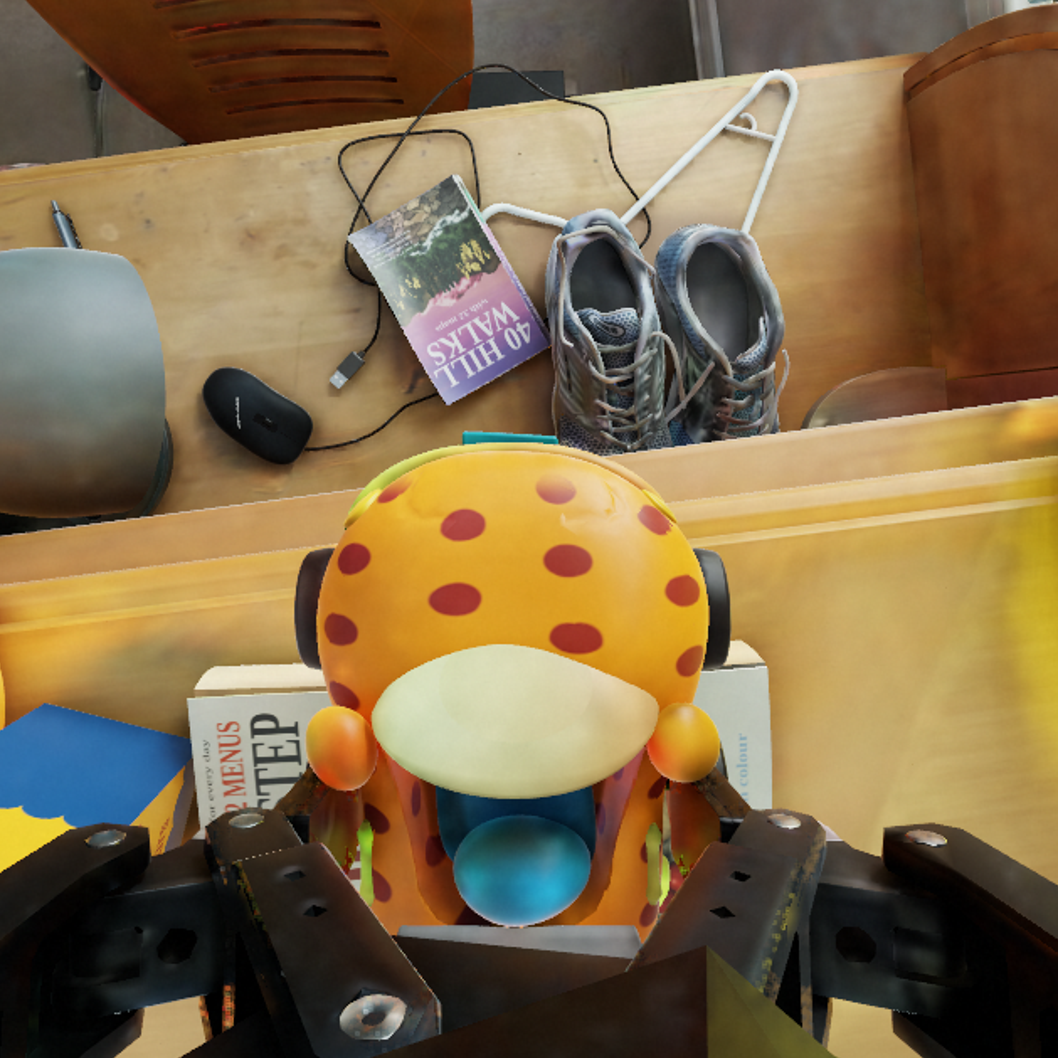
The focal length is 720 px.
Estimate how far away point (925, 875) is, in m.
0.097
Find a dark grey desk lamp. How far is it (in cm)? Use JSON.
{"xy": [79, 389], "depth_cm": 29.0}
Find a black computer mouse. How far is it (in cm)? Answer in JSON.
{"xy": [285, 419], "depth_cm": 63.1}
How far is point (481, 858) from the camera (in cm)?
13.8
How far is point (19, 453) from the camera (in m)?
0.287
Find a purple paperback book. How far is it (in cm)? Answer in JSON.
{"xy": [431, 238], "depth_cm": 62.5}
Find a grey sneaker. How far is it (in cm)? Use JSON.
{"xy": [601, 263], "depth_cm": 62.2}
